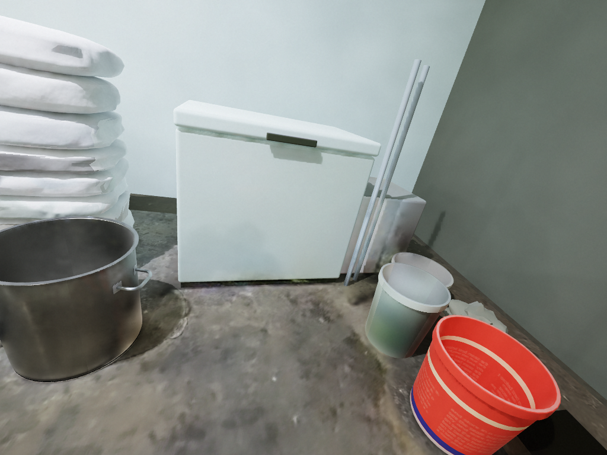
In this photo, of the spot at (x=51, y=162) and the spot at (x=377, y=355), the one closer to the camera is the spot at (x=51, y=162).
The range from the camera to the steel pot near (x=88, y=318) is 803 millimetres.
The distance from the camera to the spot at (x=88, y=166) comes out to 1034 millimetres.
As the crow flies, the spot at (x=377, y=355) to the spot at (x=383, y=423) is 286 millimetres.
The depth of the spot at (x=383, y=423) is 924 millimetres.
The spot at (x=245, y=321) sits 1212 millimetres from the camera.
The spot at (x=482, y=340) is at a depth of 1005 millimetres.
